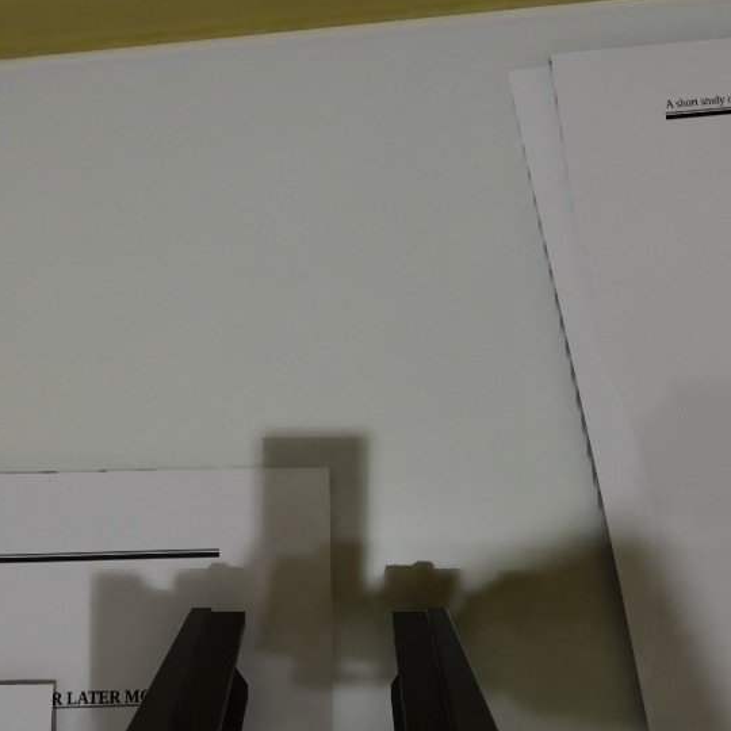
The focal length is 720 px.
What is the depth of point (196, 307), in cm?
19.7
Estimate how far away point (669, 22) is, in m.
0.208
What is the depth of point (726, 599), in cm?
18.2
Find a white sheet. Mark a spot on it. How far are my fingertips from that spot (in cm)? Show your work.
Where the fingertips would meet: at (319, 655), depth ~ 16.1 cm
White sheet: at (624, 513), depth ~ 18.5 cm
Ahead = object depth - fingertip depth = 18.5 - 16.1 = 2.4 cm
Right of the fingertips ~ 7.8 cm
Down from the fingertips ~ -2.8 cm
Total distance = sqrt(ahead**2 + right**2 + down**2) = sqrt(2.4**2 + 7.8**2 + (-2.8)**2) = 8.6 cm
